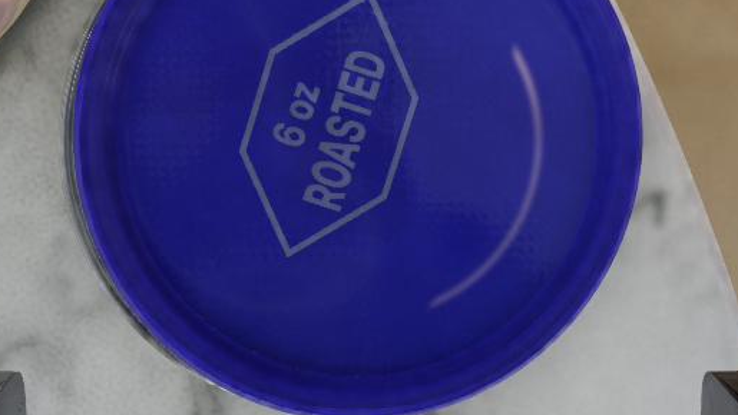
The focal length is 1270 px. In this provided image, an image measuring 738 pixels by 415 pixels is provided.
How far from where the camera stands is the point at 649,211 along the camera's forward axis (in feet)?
0.85

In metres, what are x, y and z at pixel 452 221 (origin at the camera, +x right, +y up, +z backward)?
(0.013, -0.002, -0.196)

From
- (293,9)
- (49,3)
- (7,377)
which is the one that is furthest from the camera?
(49,3)

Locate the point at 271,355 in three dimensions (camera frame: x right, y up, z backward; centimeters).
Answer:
(-1.5, -2.3, -19.7)

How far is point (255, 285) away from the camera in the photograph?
195 mm

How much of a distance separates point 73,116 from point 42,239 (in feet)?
0.25

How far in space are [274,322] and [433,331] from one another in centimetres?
2.5

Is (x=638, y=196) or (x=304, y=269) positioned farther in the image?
(x=638, y=196)

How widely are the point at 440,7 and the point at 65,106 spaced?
0.06 m

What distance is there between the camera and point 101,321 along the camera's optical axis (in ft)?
0.86

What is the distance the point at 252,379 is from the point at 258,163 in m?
0.03

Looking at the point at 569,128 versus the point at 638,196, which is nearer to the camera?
the point at 569,128

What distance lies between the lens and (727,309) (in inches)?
10.36

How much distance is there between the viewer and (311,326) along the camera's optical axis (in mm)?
197

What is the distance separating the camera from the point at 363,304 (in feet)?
0.65

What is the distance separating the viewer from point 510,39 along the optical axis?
19.4 centimetres

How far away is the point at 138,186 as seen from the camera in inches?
7.58
